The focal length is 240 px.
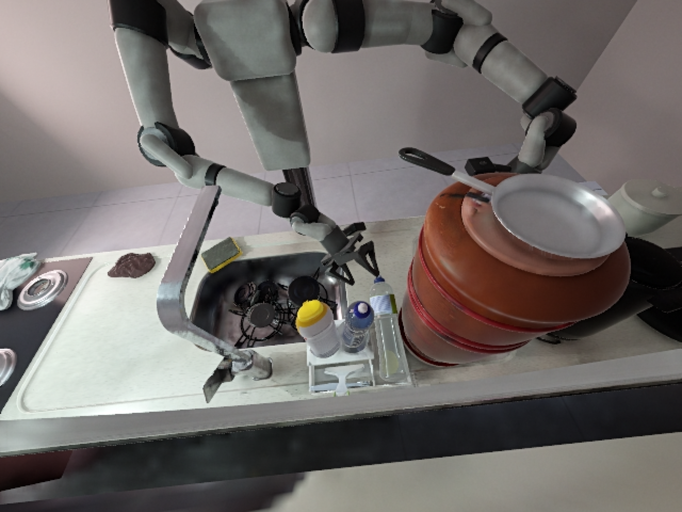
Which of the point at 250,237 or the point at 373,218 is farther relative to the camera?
the point at 373,218

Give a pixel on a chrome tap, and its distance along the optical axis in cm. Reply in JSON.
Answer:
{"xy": [175, 286], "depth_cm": 29.8}

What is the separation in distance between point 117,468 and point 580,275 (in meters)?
1.886

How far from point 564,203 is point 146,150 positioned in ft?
2.339

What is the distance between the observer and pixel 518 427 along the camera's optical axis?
1122 millimetres

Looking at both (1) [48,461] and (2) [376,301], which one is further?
(1) [48,461]

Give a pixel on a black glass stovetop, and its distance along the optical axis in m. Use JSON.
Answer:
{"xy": [29, 305], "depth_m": 0.715}

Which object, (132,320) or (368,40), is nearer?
(368,40)

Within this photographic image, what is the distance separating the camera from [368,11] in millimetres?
460

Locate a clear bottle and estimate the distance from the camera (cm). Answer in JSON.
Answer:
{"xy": [385, 304], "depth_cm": 54.5}

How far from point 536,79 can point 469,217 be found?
395 millimetres

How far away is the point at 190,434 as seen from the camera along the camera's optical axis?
0.517 metres

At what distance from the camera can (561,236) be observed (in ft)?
0.785

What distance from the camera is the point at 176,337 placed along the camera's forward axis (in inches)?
25.47

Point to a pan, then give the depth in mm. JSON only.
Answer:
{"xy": [522, 202], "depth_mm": 268}

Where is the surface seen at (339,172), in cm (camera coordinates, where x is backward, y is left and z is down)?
(-227.2, 1.5, -80.5)

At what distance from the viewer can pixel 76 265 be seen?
802 mm

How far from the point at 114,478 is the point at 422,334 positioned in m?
1.675

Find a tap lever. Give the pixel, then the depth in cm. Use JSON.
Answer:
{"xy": [212, 386], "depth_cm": 48.6}

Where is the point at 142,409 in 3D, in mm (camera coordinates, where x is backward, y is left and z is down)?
(-551, 463, 357)

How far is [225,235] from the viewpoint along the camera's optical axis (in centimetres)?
192.5

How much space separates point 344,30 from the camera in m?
0.461
